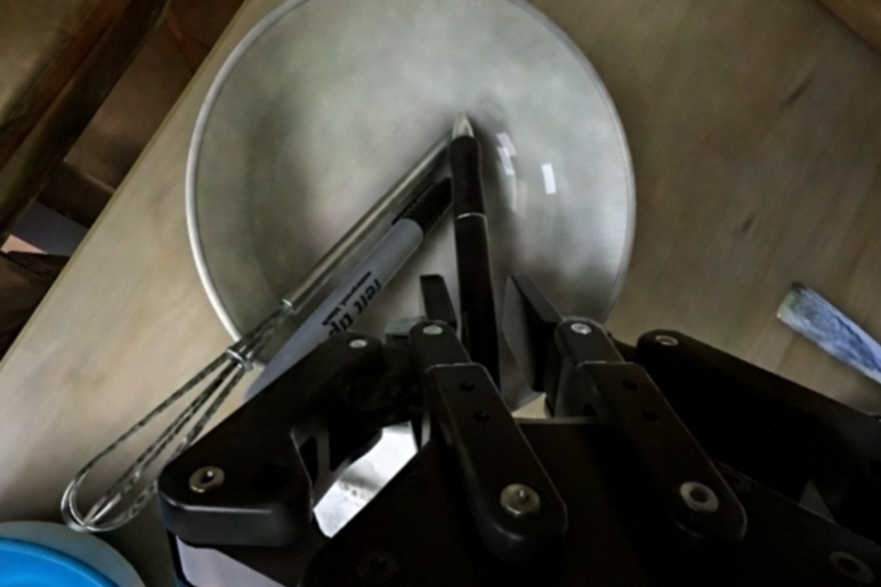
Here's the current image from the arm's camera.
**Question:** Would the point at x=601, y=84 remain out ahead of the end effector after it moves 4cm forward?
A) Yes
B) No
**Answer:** B)

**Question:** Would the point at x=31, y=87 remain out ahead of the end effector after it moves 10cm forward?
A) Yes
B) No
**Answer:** B)

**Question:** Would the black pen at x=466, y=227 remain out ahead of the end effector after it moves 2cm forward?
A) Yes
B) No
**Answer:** B)

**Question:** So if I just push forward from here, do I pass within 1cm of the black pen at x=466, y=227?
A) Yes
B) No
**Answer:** B)

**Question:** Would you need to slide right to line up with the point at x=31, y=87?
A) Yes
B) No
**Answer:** B)

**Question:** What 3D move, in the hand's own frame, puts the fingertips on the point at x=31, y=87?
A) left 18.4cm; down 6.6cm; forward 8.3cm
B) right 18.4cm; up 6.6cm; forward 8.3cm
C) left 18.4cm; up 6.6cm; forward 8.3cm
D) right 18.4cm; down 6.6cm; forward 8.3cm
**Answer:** C)

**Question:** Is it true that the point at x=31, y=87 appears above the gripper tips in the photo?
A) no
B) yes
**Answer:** B)

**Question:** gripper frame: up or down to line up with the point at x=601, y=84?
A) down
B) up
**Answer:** B)

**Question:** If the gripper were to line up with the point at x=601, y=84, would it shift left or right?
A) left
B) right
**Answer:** B)

